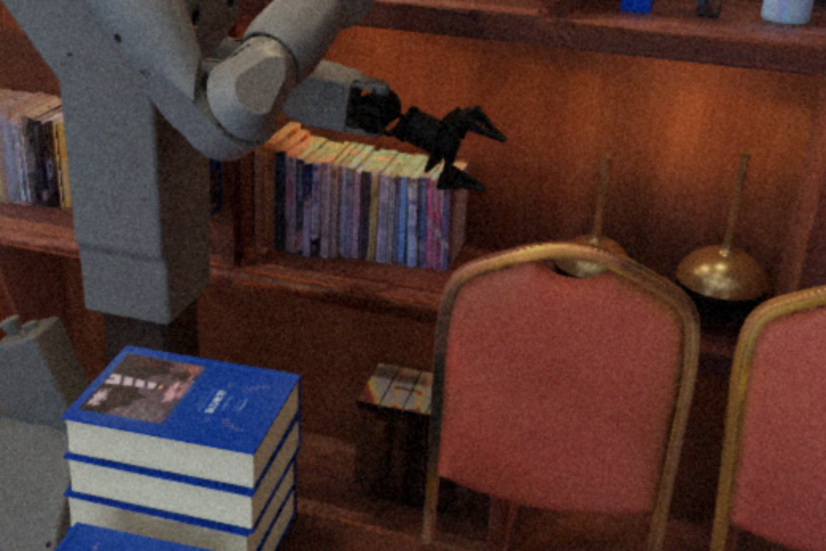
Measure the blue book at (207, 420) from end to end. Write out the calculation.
Actual size: about 22.6 cm
Endpoints: (76, 399), (286, 434)
Size in pixels = sqrt((286 - 76)^2 + (434 - 399)^2) = 213 px
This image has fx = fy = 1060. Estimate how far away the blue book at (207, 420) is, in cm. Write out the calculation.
Depth = focal length * actual size / size in pixels = 1060 * 22.6 / 213 = 112.5 cm
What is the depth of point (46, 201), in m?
2.456
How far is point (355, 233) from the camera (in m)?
2.231
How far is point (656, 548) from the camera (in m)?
1.684
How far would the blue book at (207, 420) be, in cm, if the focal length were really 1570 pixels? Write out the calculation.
Depth = focal length * actual size / size in pixels = 1570 * 22.6 / 213 = 166.6 cm
